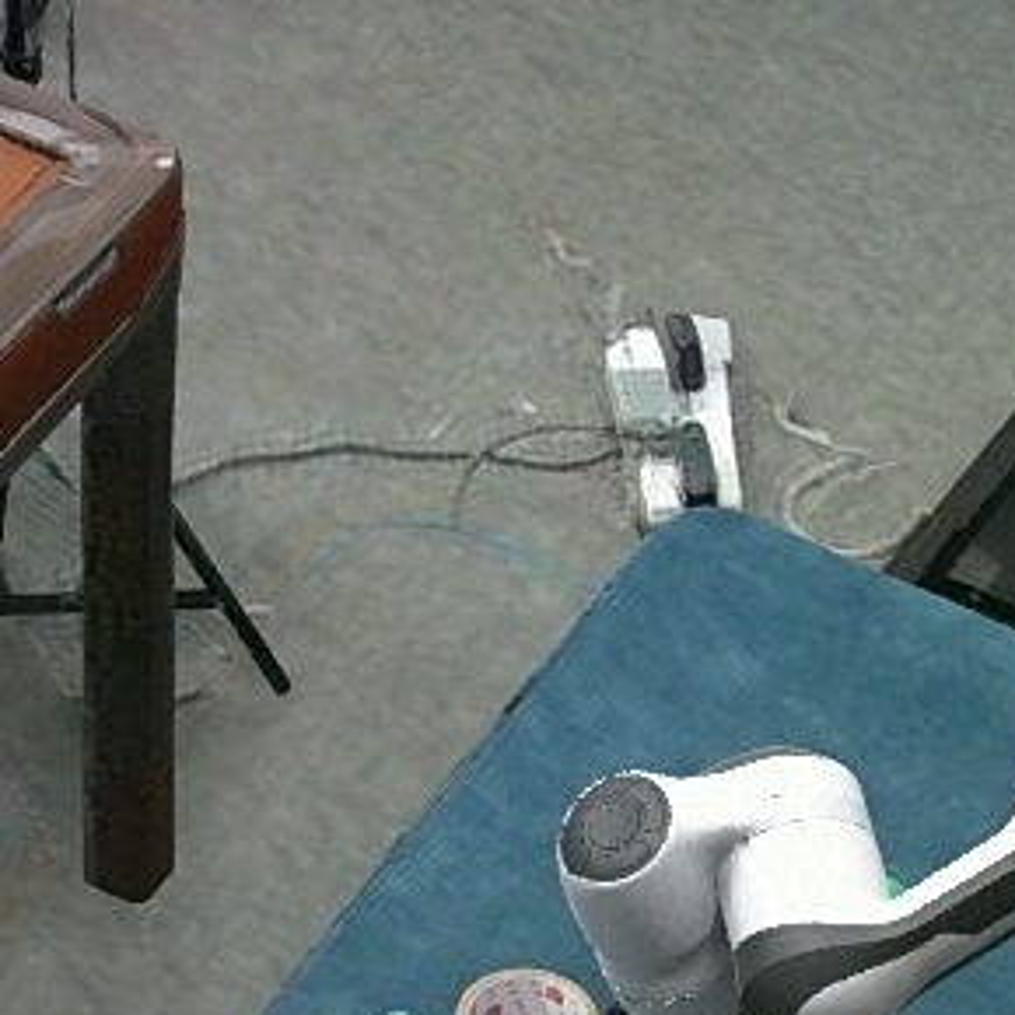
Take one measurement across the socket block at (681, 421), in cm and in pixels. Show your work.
Actual size ≈ 10.1 cm
Edges: (616, 426), (731, 418)
Size in pixels = sqrt((731 - 616)^2 + (426 - 418)^2) = 115 px
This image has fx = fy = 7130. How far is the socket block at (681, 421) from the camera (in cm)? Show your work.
Distance = focal length * actual size / size in pixels = 7130 * 10.1 / 115 = 626.2 cm
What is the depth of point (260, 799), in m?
5.870
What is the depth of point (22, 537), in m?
6.059
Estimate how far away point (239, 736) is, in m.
5.919
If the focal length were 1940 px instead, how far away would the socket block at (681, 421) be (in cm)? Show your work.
Distance = focal length * actual size / size in pixels = 1940 * 10.1 / 115 = 170.4 cm
